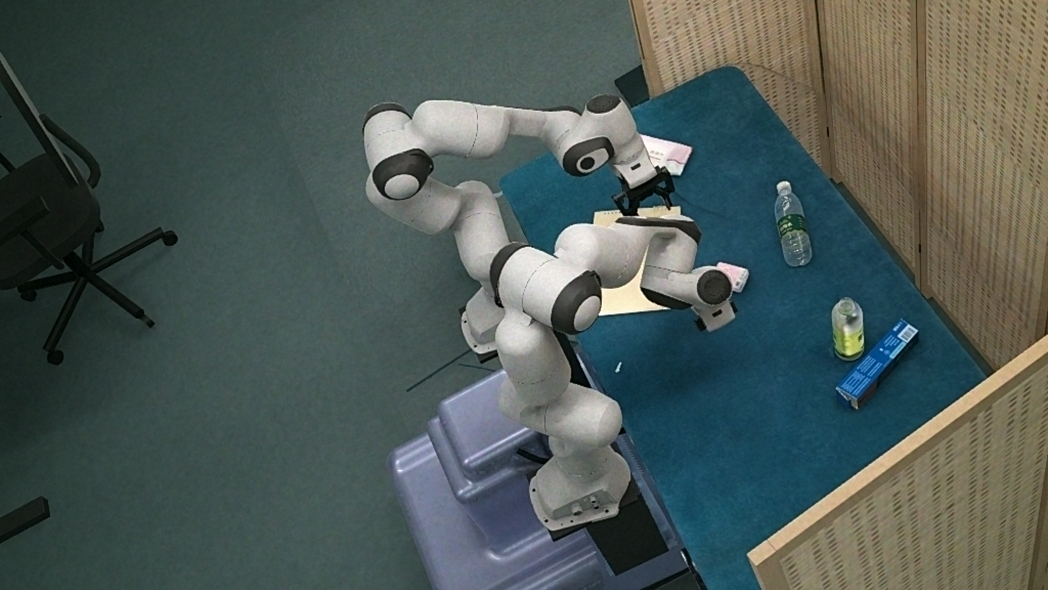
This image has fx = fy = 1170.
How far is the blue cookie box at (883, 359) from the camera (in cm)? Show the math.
True size ≈ 22.4 cm
Opposite edges: (842, 403), (914, 327)
Apparent size = √((914 − 842)² + (403 − 327)²) = 105 px
Distance = focal length × true size ÷ apparent size = 1170 × 22.4 ÷ 105 = 249.6 cm
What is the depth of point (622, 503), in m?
2.491
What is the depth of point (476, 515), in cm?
275.2
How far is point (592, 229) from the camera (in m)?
2.058
